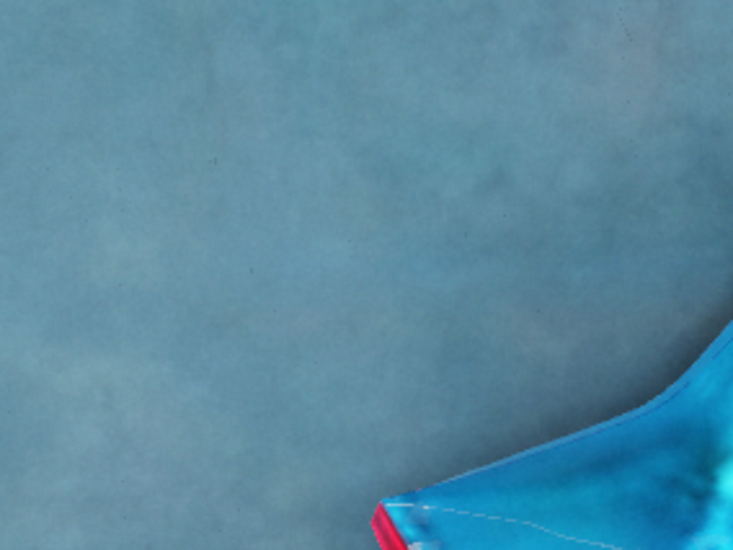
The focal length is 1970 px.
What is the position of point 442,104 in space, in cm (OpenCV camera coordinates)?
(1.6, -3.6, 42.7)

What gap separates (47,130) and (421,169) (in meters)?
0.081

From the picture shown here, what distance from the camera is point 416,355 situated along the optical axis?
1.442ft

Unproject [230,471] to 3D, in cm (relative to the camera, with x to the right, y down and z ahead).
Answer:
(-3.1, 4.4, 44.5)

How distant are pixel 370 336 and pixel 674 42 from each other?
90 millimetres

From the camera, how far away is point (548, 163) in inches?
16.96

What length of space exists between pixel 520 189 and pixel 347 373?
5.5 cm

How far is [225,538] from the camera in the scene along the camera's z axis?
448 millimetres

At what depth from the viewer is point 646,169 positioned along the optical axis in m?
0.432

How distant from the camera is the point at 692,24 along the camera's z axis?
425 millimetres

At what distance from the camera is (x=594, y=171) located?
16.98 inches

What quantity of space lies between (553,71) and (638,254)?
0.044 metres

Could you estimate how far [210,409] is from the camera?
44.1 centimetres

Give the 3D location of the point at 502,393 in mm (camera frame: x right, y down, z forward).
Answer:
(30, 26, 442)

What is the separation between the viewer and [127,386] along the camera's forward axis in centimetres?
43.9

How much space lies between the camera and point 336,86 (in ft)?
1.396
